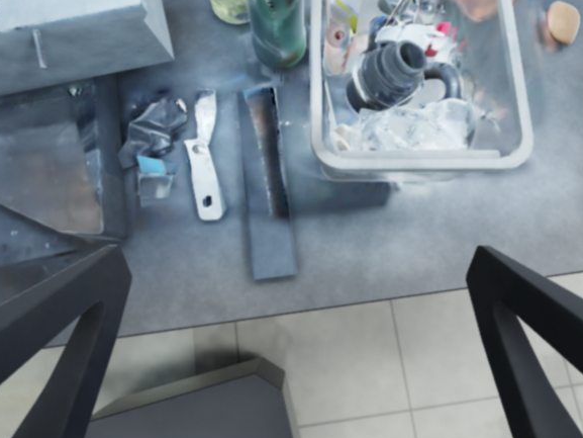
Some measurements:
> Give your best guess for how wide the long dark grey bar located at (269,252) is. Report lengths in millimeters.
Approximately 48mm
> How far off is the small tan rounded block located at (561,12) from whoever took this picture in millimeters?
Approximately 464mm
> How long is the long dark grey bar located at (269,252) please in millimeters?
Approximately 227mm
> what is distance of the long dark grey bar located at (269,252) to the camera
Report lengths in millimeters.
Approximately 394mm
